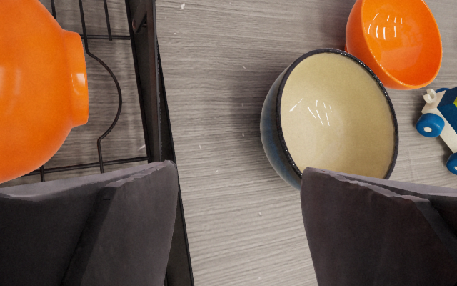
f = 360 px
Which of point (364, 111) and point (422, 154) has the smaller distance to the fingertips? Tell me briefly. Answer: My pick is point (364, 111).
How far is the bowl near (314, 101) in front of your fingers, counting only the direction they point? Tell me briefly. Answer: 7.9 inches in the pointing direction.
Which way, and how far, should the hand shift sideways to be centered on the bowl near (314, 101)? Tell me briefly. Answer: About 3.1 inches to the right, I think.
